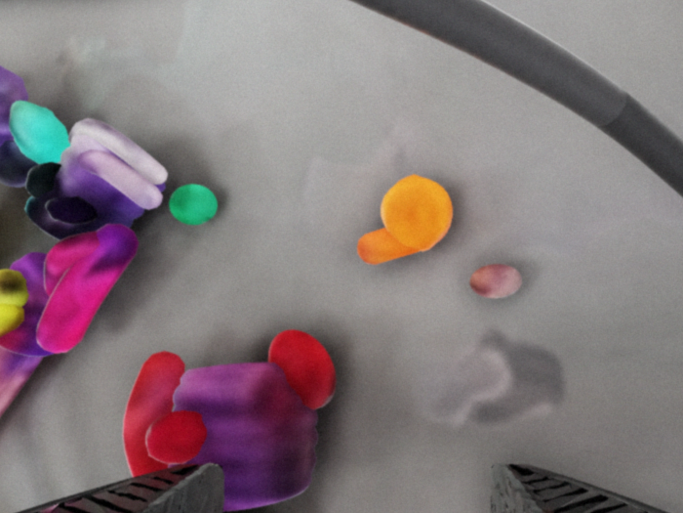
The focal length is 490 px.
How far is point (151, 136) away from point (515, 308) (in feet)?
0.374

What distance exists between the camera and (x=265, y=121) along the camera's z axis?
0.461 ft

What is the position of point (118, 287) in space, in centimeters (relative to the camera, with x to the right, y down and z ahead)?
(-6.0, 0.8, 14.3)

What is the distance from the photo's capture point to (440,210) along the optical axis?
0.102 meters

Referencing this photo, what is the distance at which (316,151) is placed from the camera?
5.24 inches

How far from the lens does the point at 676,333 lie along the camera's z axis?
9.5cm

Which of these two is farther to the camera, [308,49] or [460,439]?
[308,49]

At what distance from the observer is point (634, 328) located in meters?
0.098

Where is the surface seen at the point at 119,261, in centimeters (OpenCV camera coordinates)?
(-4.9, 0.1, 11.7)

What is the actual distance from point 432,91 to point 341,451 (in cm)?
9.1

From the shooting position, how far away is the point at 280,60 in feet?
0.471

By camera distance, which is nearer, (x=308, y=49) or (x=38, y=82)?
(x=308, y=49)

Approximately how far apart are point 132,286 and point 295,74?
73 millimetres

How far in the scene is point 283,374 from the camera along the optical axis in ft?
0.332

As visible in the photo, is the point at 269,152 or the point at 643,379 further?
the point at 269,152

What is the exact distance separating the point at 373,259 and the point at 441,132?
3.9cm

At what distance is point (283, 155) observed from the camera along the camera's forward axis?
0.136 meters
